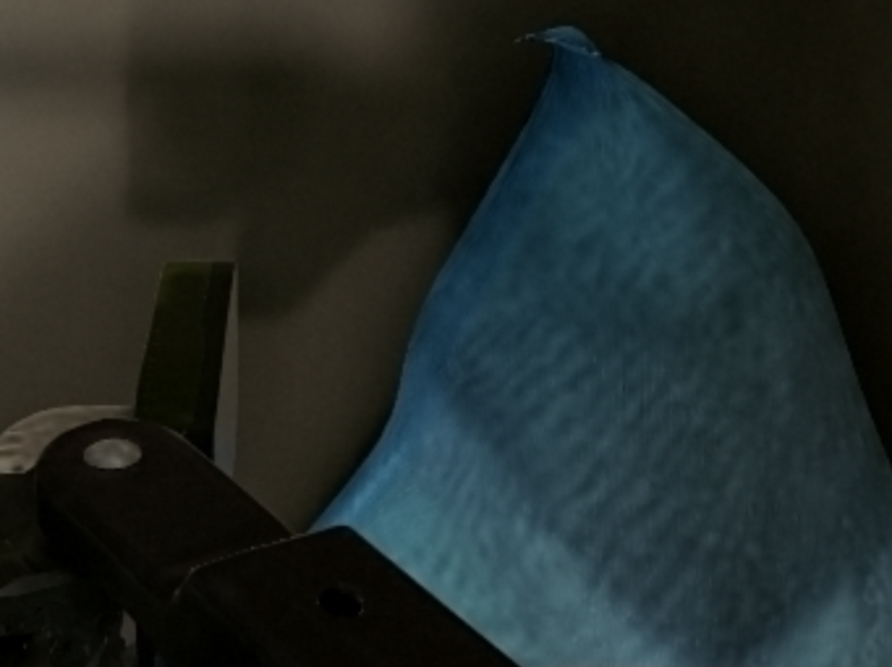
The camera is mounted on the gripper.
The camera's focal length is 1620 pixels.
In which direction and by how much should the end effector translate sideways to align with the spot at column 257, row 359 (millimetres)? left: 36
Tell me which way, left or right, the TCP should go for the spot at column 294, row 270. left
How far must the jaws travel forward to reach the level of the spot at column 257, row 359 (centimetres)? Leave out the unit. 0.7
